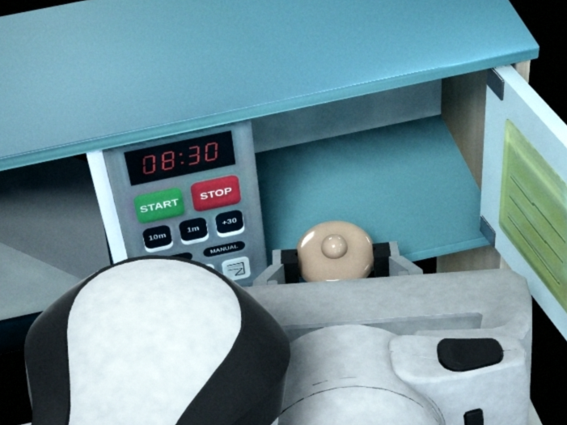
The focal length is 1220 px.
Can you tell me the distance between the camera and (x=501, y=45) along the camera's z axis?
25.76 inches

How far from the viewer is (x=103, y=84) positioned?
0.66 metres

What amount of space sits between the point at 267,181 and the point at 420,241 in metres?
0.11

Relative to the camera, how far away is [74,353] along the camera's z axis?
1.431ft

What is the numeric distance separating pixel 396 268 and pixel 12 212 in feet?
0.74

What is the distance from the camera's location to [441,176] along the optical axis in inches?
31.00

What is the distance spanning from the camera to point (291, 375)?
1.866 ft

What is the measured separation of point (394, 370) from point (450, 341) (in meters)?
0.04

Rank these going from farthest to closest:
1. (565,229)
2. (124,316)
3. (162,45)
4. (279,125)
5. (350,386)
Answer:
1. (279,125)
2. (162,45)
3. (565,229)
4. (350,386)
5. (124,316)

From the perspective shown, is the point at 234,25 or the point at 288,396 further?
the point at 234,25

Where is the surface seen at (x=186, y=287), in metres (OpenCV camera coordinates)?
(-0.036, 0.028, 0.455)

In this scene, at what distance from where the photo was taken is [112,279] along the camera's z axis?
0.46 metres

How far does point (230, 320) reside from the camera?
0.45m

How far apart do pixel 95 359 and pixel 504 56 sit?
0.32 m

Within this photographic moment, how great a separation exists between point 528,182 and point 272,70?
15.1 centimetres

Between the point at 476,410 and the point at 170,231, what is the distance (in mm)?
207

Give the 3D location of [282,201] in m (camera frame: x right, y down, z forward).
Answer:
(-0.001, -0.007, 0.782)

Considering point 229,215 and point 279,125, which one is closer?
point 229,215

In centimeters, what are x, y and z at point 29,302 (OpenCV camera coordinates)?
(-14.6, 5.2, 70.3)

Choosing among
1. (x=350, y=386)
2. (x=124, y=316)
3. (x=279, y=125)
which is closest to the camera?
(x=124, y=316)

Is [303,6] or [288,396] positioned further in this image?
[303,6]

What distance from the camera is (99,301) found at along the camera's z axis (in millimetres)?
450

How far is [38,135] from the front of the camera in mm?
631
